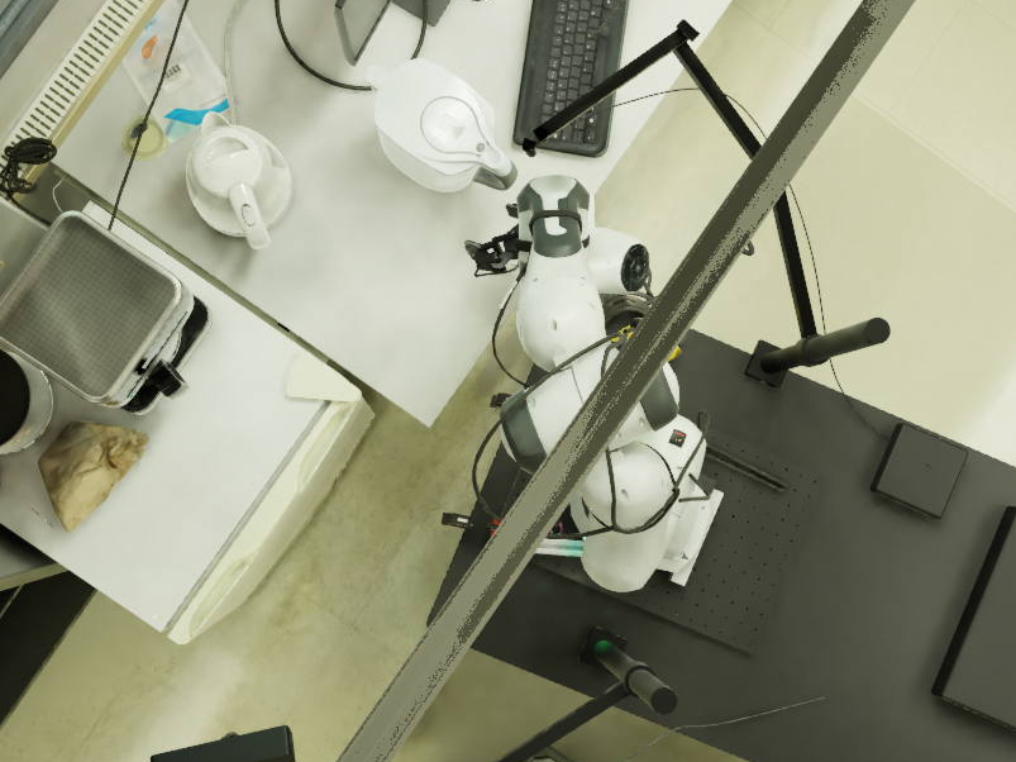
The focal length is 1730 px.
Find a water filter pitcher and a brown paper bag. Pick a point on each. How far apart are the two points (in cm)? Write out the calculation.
Water filter pitcher: pixel (438, 181), depth ~ 271.0 cm
Brown paper bag: pixel (82, 487), depth ~ 258.2 cm
Gap across the image ~ 70.5 cm
Depth gap = 271.0 - 258.2 = 12.8 cm
Straight-line distance = sqrt(gap across the image**2 + depth gap**2) = sqrt(70.5**2 + 12.8**2) = 71.7 cm
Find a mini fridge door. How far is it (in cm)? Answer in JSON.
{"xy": [234, 576], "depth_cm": 269.3}
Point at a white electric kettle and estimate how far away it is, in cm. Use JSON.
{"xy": [222, 186], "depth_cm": 257.7}
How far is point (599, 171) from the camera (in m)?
2.87
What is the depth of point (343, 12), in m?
2.34
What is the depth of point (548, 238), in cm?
220.4
